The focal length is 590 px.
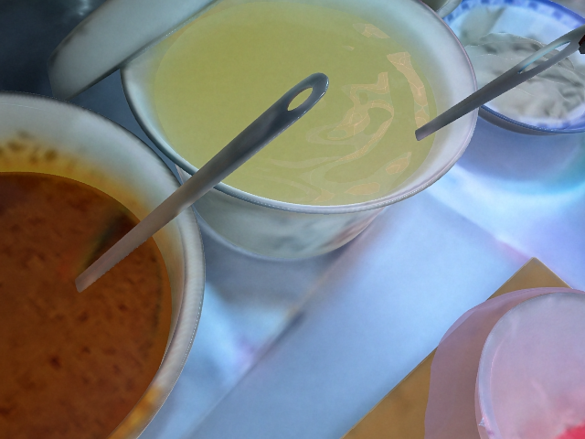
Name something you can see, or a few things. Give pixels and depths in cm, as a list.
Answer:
- steel ladle [515,80]: 33.9 cm

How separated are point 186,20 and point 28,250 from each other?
0.515 feet

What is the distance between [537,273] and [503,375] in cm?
11.1

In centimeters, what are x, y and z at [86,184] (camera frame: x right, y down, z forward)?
(-12.5, -2.1, 35.5)

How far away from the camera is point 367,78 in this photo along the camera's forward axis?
40.7cm

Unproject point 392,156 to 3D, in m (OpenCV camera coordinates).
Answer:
(0.063, -0.040, 0.369)

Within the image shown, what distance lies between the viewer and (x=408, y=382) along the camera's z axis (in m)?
0.370

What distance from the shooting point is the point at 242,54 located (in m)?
0.404

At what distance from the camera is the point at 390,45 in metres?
0.428

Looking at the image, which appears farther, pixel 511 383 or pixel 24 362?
pixel 511 383

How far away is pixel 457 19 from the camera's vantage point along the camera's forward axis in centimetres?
54.7

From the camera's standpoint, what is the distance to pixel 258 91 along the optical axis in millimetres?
386

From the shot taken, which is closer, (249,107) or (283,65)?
(249,107)

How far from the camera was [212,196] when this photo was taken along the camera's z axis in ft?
1.180

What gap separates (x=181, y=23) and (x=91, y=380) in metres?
0.200

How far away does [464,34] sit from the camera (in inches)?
21.93

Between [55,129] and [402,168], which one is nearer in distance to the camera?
[55,129]
